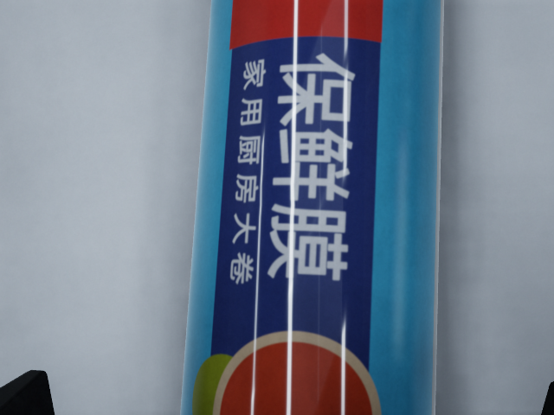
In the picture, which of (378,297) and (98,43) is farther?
(98,43)

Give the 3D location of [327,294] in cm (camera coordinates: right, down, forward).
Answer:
(1.0, 1.7, 12.0)

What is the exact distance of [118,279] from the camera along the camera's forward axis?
179 mm

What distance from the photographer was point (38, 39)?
18.9 cm

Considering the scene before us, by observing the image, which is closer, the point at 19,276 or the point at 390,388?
the point at 390,388

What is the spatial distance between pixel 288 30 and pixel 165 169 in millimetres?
70

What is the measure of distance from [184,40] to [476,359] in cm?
12.6

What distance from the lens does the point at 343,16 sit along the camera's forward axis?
12.8 cm

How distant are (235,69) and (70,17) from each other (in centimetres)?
8.2

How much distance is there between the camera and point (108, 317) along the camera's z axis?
0.18m

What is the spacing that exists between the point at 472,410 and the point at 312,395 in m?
0.07

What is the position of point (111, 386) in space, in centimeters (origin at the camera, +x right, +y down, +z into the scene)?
(-4.7, 5.0, 17.5)

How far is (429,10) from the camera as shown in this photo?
13.8cm

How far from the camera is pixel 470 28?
0.19 m

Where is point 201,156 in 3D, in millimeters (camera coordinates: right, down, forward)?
(-18, -12, 144)

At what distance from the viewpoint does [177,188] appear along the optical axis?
18.2 centimetres

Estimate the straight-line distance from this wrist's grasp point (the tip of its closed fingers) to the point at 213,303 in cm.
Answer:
2.7

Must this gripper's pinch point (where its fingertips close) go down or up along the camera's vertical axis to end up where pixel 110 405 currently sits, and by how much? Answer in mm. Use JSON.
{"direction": "down", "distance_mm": 20}

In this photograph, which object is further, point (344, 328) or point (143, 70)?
point (143, 70)

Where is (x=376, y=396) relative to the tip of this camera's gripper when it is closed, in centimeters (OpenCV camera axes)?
(1.6, 0.1, 0.7)

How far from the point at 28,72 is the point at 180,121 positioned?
4.9 cm

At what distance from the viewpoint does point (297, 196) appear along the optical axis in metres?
0.12

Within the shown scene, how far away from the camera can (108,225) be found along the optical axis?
181 mm

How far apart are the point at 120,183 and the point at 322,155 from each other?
81 millimetres

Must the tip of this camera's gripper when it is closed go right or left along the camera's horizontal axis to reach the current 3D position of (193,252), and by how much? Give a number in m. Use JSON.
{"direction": "left", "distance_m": 0.022}
